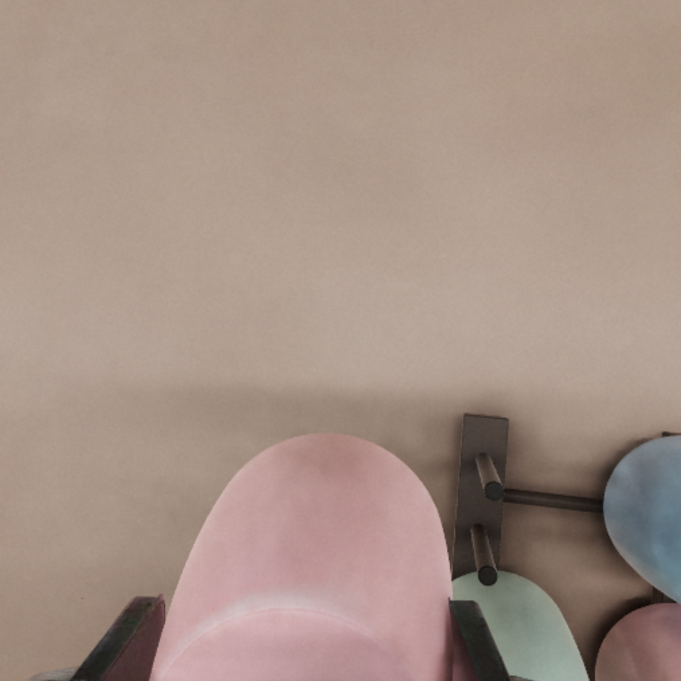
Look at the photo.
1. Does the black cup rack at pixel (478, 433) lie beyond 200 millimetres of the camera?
yes
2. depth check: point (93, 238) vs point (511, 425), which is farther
Between point (511, 425) and point (93, 238), the one that lies farther from the camera is point (93, 238).
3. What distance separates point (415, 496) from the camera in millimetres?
Measured from the camera, point (415, 496) is 177 millimetres away.
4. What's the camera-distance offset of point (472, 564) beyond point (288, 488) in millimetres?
In this image, point (472, 564) is behind point (288, 488) by roughly 180 millimetres.
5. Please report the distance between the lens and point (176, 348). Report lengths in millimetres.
The camera is separated from point (176, 348) by 389 millimetres.
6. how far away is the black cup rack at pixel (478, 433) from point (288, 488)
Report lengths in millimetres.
The direct distance between point (288, 488) and the black cup rack at pixel (478, 433) works out to 204 millimetres.
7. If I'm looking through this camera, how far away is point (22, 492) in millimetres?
The camera is separated from point (22, 492) by 404 millimetres.
